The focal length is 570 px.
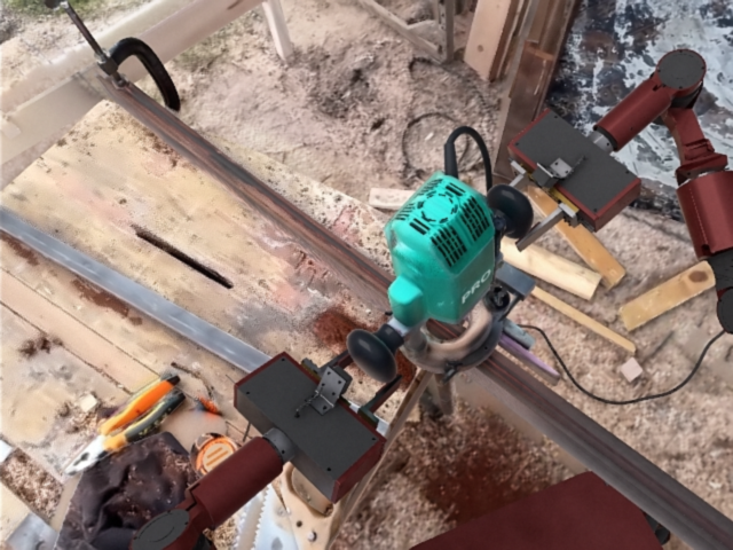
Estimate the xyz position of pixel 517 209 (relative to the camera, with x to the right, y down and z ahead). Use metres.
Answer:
(0.182, -0.080, 0.687)

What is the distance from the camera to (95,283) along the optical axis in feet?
3.217

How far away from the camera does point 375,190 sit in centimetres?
204.3

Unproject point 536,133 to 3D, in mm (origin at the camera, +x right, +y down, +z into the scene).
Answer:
(226, -188, 754)

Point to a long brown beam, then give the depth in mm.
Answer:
(639, 477), 690 mm

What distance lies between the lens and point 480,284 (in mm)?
641

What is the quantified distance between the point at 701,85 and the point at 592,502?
0.869m

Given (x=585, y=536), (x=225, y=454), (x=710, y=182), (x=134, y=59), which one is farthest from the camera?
(x=134, y=59)

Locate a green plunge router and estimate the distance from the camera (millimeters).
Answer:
(431,227), 550 millimeters

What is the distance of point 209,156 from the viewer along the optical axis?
103.8cm

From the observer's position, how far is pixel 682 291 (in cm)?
172.3

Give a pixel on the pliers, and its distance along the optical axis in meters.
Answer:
(132,413), 0.863 meters

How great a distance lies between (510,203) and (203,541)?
49.2 centimetres

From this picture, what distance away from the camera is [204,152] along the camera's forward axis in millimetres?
1044

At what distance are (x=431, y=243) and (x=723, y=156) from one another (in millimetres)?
437

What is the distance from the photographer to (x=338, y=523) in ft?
2.411

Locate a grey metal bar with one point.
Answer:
[52, 250]

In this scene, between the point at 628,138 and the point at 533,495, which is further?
the point at 533,495

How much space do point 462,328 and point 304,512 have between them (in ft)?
1.068

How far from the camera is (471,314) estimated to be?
31.24 inches

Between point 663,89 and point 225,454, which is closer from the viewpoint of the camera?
point 663,89
